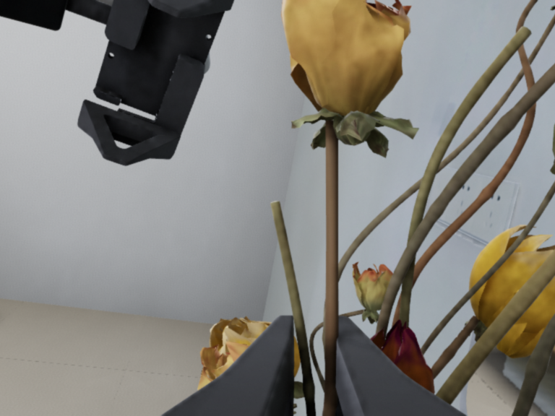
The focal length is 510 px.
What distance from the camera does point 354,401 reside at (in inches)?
2.42

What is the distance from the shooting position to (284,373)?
74mm

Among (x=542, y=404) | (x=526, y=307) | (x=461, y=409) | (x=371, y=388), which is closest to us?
(x=371, y=388)

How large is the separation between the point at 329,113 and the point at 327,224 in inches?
0.68

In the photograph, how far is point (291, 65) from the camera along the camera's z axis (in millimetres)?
73

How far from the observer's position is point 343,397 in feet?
0.241

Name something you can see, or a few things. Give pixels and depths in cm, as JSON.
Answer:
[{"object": "dried rose", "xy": [360, 50], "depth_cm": 6.1}, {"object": "leafy dried flower stem", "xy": [469, 166], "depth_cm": 10.6}]

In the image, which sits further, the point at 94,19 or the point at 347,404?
the point at 94,19

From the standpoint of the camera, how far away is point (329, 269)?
0.256 ft

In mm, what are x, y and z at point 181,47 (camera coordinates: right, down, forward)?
(-68, -114, 366)

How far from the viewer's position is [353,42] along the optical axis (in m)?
0.061

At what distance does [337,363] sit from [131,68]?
1.101 feet

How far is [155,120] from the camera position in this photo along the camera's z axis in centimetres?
37.0

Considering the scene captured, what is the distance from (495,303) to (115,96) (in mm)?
302

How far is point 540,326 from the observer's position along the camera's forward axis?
0.166 meters

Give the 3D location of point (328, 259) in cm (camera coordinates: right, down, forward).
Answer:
(0.8, 0.8, 7.8)

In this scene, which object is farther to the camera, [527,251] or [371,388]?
[527,251]
